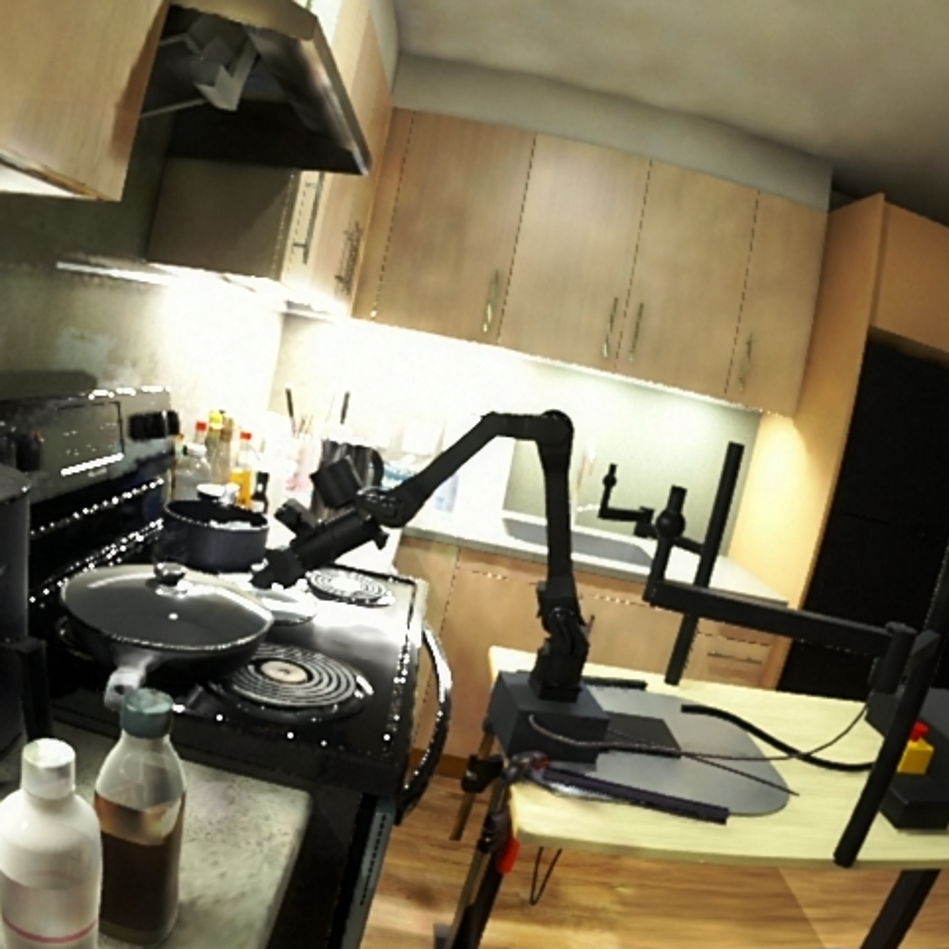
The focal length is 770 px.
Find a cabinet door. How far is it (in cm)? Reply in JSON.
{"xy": [436, 207], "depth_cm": 247.8}
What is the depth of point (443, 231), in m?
2.487
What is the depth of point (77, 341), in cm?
129.7
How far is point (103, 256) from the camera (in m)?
1.312
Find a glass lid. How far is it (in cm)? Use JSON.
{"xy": [201, 621], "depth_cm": 86.8}
